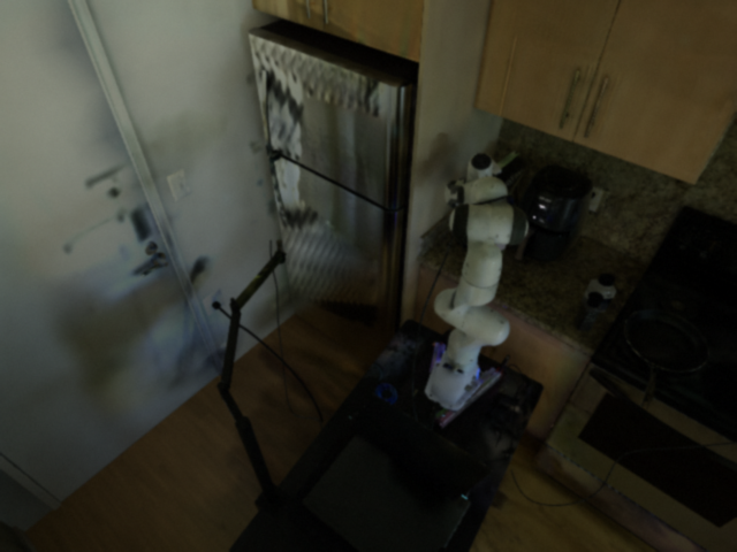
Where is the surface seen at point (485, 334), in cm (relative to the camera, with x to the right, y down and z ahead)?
(35.9, 17.9, 150.2)

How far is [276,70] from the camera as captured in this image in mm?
1864

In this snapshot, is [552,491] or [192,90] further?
[552,491]

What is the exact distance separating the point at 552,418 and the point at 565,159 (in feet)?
3.838

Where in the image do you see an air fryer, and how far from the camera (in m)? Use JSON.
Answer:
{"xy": [557, 219], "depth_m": 2.004}

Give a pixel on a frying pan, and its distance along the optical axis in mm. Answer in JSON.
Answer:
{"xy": [652, 334], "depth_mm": 1797}

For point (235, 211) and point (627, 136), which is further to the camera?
point (235, 211)

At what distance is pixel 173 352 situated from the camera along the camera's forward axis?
2.439 m

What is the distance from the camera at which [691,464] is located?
173.2 cm

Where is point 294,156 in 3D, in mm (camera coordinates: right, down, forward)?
(-320, -514, 2107)

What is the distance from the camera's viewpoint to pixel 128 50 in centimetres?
160.6

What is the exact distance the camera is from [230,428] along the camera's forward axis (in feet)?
8.512

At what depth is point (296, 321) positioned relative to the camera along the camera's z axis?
3104 mm

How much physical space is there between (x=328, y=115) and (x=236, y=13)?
1.741 ft

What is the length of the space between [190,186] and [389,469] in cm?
138.3

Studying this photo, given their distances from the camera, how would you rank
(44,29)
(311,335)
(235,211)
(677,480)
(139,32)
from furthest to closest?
(311,335) > (235,211) > (677,480) > (139,32) > (44,29)

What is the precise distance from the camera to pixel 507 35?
5.526ft

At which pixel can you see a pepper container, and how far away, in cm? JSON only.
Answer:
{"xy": [586, 323], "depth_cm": 185.7}

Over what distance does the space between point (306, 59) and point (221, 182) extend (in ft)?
2.348

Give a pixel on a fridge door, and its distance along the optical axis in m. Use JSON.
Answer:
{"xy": [357, 278], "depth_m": 2.326}

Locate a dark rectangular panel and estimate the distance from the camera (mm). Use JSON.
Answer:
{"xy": [407, 489], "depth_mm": 1467}

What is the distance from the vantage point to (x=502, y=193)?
1404mm
